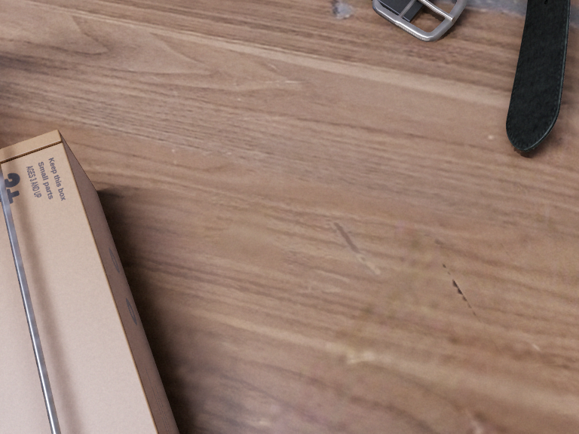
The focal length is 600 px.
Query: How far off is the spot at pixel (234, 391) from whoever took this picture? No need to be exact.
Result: roughly 0.30 m
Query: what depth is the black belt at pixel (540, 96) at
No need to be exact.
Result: roughly 0.35 m
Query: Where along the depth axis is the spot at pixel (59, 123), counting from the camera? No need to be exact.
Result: roughly 0.37 m
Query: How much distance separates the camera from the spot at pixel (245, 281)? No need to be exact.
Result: roughly 0.32 m
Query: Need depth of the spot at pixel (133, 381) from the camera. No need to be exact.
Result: roughly 0.24 m
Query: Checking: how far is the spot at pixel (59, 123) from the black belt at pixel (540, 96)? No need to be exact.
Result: roughly 0.29 m
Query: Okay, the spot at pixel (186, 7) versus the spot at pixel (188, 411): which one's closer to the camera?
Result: the spot at pixel (188, 411)
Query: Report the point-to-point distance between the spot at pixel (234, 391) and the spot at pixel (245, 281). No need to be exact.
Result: roughly 0.06 m
